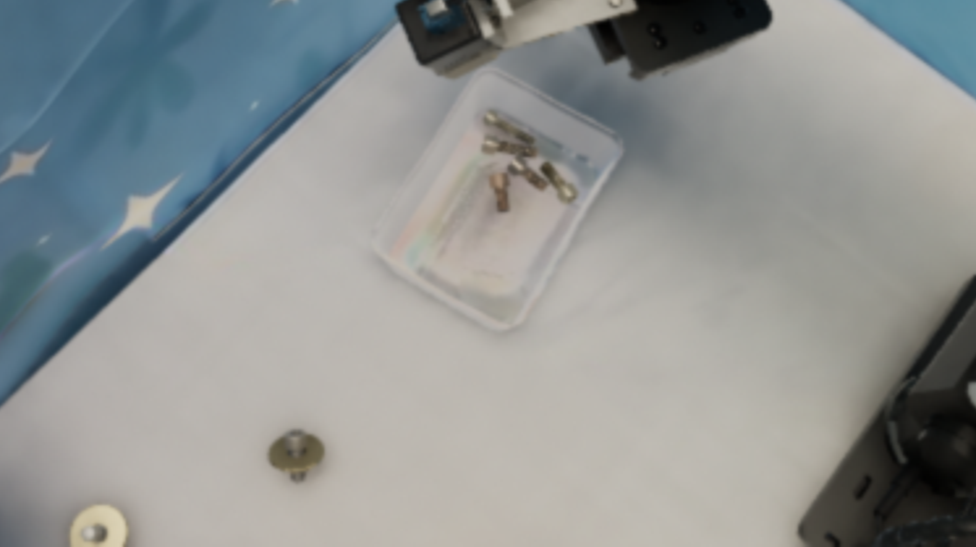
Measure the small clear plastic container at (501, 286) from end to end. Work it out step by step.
Physical size ≈ 14.4 cm
Opposite edges: (436, 298), (554, 100)
Size in pixels = √((554 − 436)² + (298 − 100)²) = 230 px
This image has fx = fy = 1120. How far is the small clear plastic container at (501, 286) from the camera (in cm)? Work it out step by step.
Distance from the camera = focal length × physical size ÷ size in pixels = 1120 × 14.4 ÷ 230 = 70.1 cm
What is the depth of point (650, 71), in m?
0.459
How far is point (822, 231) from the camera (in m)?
0.710
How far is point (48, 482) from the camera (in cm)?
64.7
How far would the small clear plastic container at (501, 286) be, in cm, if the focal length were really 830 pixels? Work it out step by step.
Distance from the camera = focal length × physical size ÷ size in pixels = 830 × 14.4 ÷ 230 = 52.0 cm
